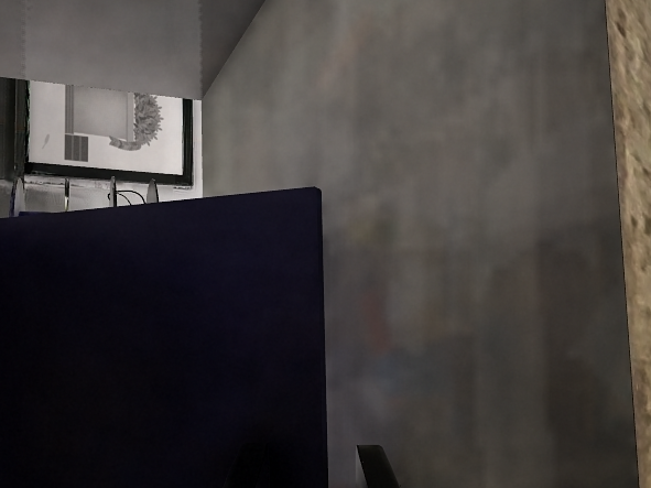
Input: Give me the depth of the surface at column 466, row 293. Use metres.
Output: Approx. 0.115 m
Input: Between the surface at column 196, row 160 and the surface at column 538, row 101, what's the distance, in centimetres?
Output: Approx. 113.1 cm
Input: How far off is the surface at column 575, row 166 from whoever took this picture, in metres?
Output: Approx. 0.091 m
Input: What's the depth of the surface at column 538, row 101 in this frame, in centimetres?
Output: Approx. 9.8 cm
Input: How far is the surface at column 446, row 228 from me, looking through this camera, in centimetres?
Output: Approx. 12.1 cm
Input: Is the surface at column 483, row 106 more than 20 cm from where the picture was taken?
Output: No
